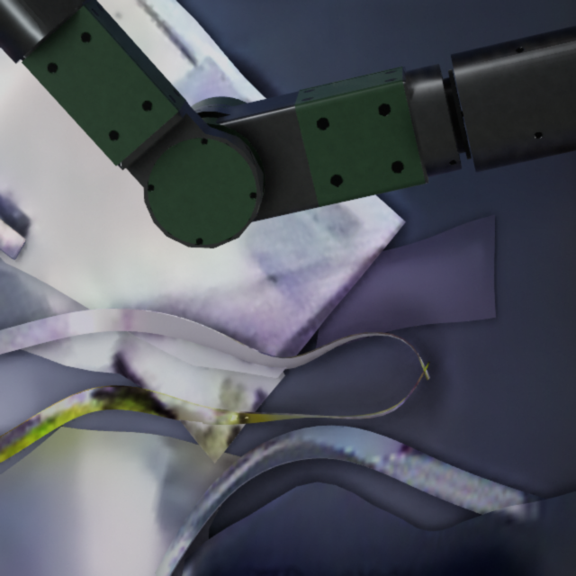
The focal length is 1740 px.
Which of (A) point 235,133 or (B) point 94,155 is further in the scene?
(B) point 94,155

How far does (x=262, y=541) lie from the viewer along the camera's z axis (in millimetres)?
1153

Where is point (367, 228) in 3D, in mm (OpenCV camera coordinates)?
(53, -40, 1164)

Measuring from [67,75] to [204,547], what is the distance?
39.2 cm

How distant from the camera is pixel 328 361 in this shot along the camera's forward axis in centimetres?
116.9

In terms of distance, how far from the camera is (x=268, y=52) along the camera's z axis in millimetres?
1179

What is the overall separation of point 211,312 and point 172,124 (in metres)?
0.285

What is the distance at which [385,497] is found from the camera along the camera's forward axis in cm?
116.4

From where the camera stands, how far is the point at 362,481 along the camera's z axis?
1.165 m

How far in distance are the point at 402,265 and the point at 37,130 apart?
0.865 feet

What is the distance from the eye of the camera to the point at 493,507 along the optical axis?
1.154 meters

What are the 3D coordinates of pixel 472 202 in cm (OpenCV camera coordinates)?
(12.4, -5.7, 116.6)

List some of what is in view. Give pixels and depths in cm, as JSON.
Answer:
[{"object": "purple-grey flat sheet", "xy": [391, 292], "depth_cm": 116.6}, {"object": "long thin strip", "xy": [26, 337], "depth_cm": 117.2}]

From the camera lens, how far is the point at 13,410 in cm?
118.4

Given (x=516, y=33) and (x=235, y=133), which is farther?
(x=516, y=33)

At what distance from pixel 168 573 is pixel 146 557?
0.024 meters

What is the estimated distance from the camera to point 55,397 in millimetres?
1182
